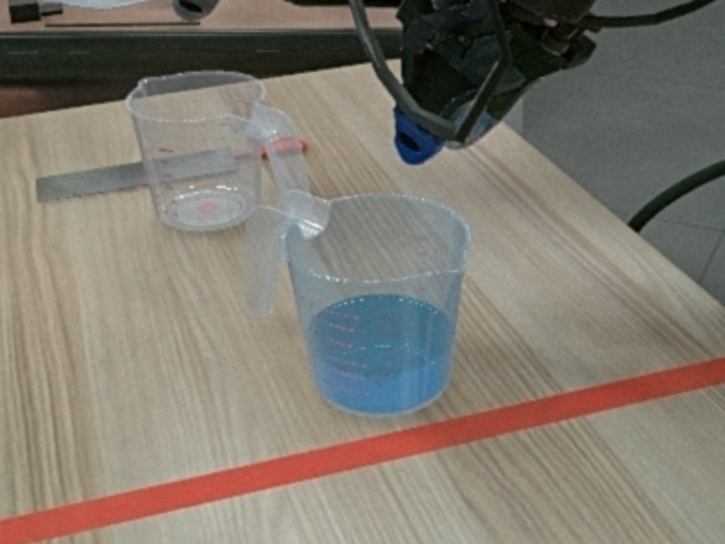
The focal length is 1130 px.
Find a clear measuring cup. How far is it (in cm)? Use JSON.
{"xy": [376, 348], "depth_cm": 54.1}
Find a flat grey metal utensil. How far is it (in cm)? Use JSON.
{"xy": [90, 183], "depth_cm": 84.5}
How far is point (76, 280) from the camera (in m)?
0.718
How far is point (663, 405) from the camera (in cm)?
56.7
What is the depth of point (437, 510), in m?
0.507
